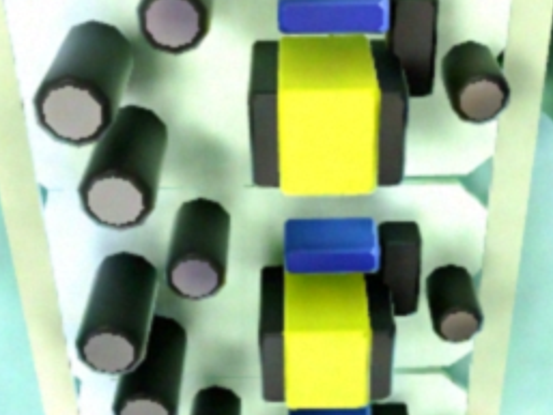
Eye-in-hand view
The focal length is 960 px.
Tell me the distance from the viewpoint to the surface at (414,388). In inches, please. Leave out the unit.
5.2
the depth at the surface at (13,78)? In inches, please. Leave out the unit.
4.3
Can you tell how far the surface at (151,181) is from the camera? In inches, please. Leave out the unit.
3.9
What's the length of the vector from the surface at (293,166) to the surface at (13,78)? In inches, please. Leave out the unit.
1.3
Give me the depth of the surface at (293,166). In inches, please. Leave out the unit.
3.8
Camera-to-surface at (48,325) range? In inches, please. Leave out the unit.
5.0
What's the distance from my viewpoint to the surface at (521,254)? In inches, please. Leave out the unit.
4.8
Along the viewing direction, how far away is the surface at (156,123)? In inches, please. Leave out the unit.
4.3
